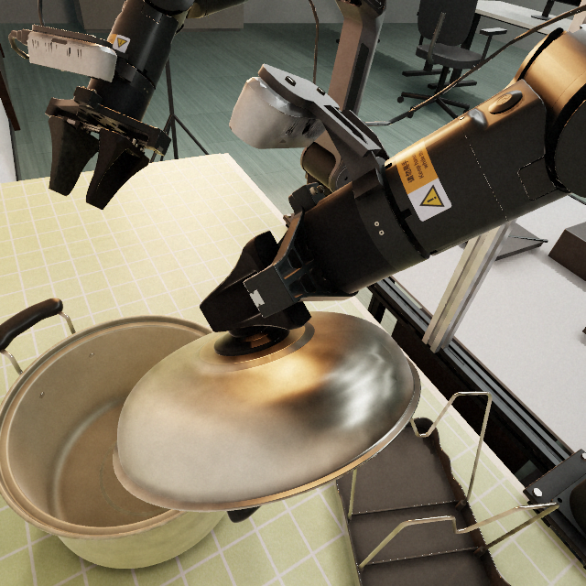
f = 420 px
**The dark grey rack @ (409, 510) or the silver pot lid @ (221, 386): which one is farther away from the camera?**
dark grey rack

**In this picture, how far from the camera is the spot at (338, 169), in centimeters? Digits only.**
68.7

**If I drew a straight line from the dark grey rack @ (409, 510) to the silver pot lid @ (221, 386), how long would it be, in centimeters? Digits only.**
33.4

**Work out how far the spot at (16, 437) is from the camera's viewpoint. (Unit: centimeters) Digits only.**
37.4

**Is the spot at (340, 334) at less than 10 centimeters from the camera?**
Nope.

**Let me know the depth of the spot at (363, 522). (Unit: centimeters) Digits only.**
44.7

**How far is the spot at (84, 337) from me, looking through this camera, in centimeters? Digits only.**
44.1

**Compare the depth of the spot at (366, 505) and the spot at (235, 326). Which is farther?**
spot at (366, 505)

